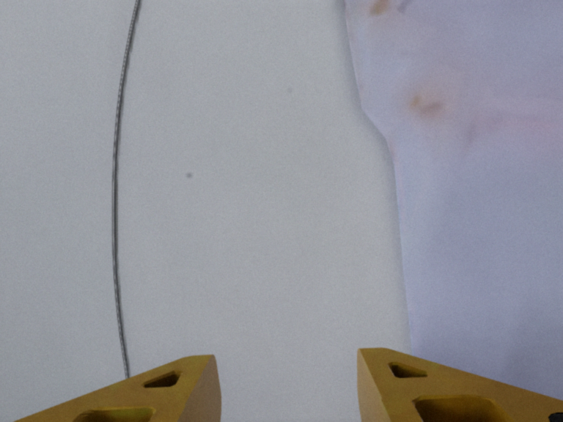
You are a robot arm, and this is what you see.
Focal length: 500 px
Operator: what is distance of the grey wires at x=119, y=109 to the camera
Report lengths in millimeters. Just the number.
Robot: 161
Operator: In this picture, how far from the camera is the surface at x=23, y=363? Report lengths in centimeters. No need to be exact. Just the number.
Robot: 18
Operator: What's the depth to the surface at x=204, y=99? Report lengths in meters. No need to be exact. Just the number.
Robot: 0.16
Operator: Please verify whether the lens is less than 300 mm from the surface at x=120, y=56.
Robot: Yes
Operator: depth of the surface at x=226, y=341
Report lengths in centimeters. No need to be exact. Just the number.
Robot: 17
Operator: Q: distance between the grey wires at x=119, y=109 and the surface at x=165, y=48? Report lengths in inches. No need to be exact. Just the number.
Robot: 1
